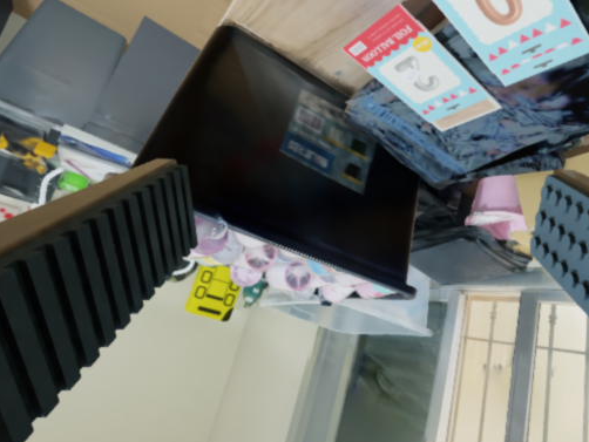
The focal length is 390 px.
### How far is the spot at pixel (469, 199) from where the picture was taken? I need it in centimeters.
105.7

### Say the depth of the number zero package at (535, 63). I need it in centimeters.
50.7

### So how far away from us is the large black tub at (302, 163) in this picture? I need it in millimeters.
732

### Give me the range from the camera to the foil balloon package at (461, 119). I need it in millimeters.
659

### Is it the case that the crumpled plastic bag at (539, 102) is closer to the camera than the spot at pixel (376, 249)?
yep

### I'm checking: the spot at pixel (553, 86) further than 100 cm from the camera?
nope

